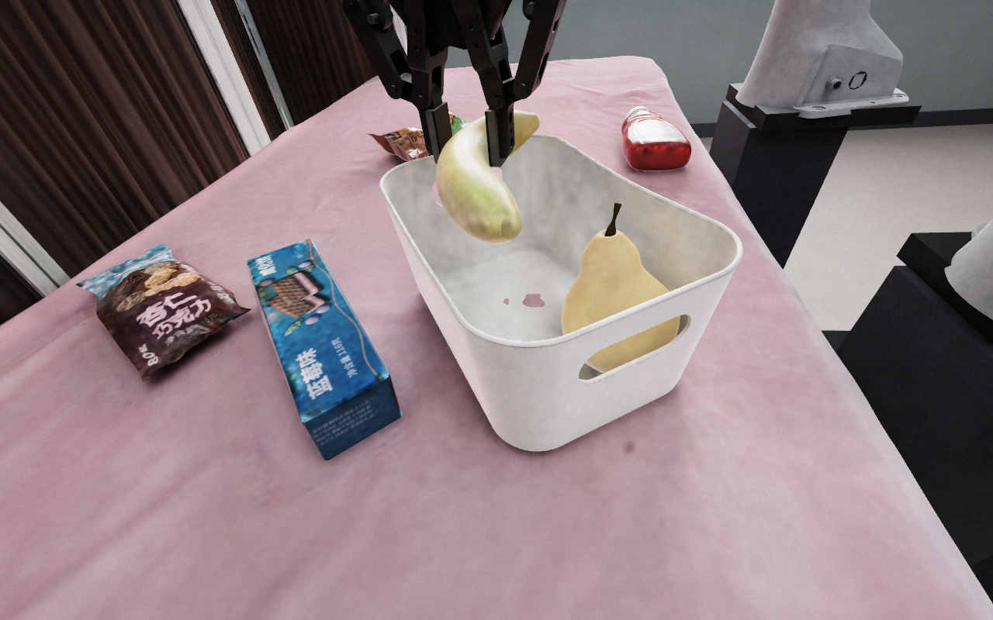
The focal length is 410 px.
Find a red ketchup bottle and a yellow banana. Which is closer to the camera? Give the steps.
Red ketchup bottle: at (662, 149), depth ≈ 51.4 cm
Yellow banana: at (496, 220), depth ≈ 18.7 cm
Comparison: 18.7 < 51.4
Closer: yellow banana
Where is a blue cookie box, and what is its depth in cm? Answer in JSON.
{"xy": [333, 393], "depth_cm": 25.1}
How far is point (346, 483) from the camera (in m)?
0.255
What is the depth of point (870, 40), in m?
0.560
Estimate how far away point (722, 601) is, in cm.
19.3
